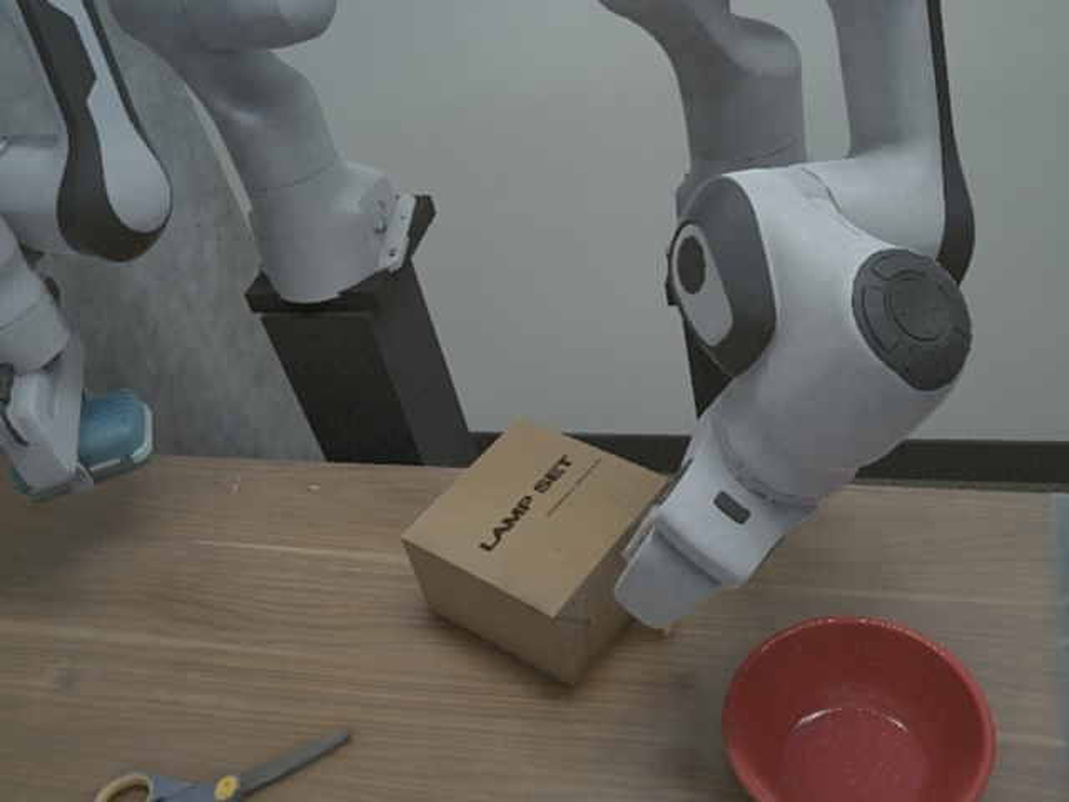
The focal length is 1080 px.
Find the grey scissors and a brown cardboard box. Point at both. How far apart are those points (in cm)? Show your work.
Grey scissors: pixel (222, 789), depth ≈ 77.5 cm
Brown cardboard box: pixel (550, 550), depth ≈ 78.1 cm
Difference across the image ≈ 29.1 cm
Depth difference = 78.1 - 77.5 = 0.6 cm
Distance = √(difference across the image² + depth difference²) = √(29.1² + 0.6²) = 29.1 cm
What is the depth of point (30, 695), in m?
0.897
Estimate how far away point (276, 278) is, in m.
1.239
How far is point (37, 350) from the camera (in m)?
0.867
